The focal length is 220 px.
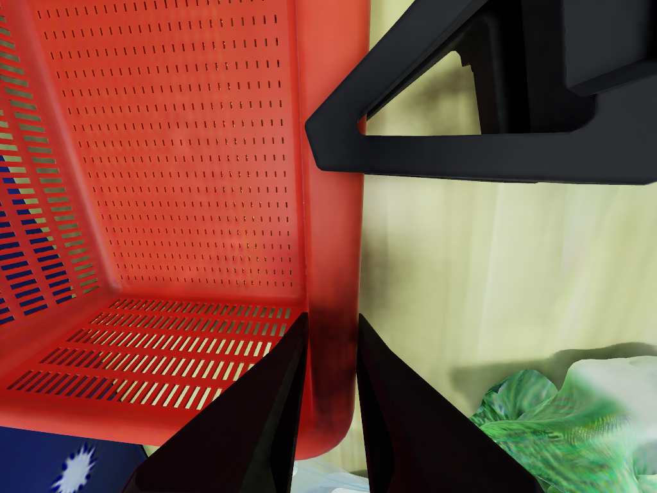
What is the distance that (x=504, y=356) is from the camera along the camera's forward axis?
20.3 cm

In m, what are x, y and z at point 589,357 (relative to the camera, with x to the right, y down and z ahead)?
(0.236, 0.101, 0.195)

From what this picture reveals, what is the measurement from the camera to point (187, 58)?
150 millimetres

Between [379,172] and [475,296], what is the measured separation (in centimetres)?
18.0

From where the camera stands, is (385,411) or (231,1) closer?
(385,411)

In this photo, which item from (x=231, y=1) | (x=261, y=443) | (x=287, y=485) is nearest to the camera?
(x=261, y=443)

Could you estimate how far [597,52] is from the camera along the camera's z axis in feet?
0.146

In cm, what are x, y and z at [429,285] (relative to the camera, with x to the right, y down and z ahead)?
(8.9, 3.5, 18.9)

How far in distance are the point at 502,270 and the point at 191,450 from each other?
0.721 ft

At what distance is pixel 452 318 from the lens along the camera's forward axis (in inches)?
7.71

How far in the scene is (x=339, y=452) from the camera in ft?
0.864

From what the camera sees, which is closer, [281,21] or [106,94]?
[281,21]

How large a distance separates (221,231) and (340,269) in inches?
5.76

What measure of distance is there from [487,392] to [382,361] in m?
0.235

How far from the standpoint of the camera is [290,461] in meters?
0.073

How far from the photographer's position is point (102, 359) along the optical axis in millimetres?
154

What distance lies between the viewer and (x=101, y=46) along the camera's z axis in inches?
6.02
